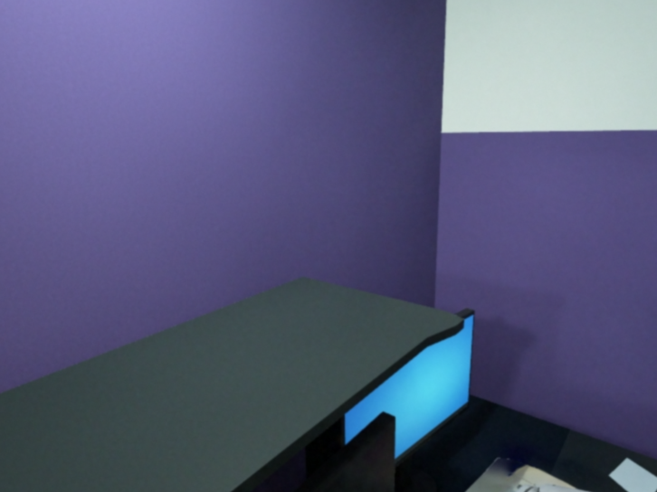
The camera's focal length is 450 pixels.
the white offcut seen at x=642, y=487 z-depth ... 1.160 m.
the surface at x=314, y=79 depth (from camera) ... 1.056 m.
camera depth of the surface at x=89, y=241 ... 0.711 m.
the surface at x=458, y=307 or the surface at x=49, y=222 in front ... The surface at x=49, y=222.
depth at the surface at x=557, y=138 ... 1.370 m.
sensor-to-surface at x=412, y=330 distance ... 0.762 m.
